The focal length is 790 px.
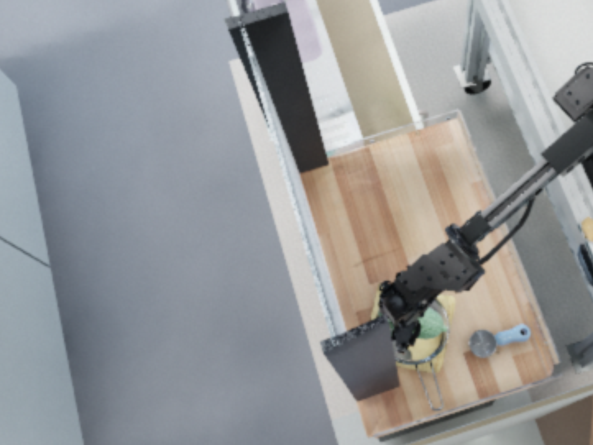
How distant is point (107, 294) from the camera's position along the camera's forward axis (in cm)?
167.2

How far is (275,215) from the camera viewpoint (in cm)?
167.3

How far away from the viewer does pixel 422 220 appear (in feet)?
3.568

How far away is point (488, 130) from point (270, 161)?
1.560ft

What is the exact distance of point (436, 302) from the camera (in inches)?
40.13

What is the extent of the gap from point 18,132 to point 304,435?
0.872m

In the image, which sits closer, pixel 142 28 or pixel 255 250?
pixel 255 250

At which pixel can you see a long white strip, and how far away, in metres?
[381, 27], 1.281 metres

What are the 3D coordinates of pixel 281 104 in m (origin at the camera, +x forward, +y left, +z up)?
(0.935, 0.016, 0.139)

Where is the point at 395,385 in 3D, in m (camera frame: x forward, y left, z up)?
(1.002, -0.127, -0.208)

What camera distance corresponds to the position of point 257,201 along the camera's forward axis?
169.0 centimetres

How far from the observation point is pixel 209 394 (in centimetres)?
157.5

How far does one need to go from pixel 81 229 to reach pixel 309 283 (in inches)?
19.84

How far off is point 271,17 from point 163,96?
106.8 centimetres

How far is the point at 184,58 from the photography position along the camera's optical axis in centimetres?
182.4

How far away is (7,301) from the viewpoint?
55.70 inches
